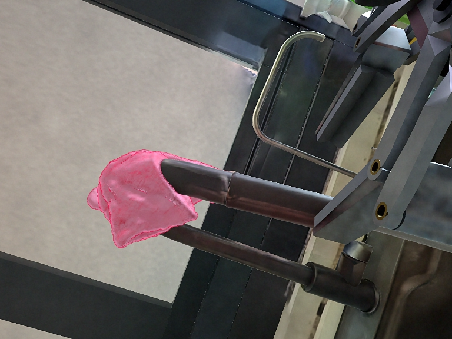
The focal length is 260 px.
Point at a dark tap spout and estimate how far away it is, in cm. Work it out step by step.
Location: (304, 205)
Edges: (240, 210), (248, 176)
Size in the image = √((248 - 240)² + (210 - 176)²) = 35 px
Physical size ≈ 2.8 cm
Distance = focal length × physical size / size in the image = 260 × 2.8 / 35 = 20.8 cm
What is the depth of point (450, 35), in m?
0.078
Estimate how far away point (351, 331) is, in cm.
42.3
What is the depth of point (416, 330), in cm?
38.6
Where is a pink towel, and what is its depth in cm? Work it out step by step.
Location: (122, 202)
Edges: (137, 150), (171, 228)
Size in the image = √((171 - 137)² + (228 - 150)²) = 85 px
Physical size ≈ 7.4 cm
Distance = focal length × physical size / size in the image = 260 × 7.4 / 85 = 22.6 cm
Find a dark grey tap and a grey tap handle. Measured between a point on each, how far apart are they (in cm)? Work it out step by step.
Dark grey tap: at (353, 287), depth ≈ 39.7 cm
Grey tap handle: at (364, 248), depth ≈ 39.8 cm
Difference across the image ≈ 6.0 cm
Depth difference = 39.8 - 39.7 = 0.1 cm
Total distance = √(difference across the image² + depth difference²) = √(6.0² + 0.1²) = 6.0 cm
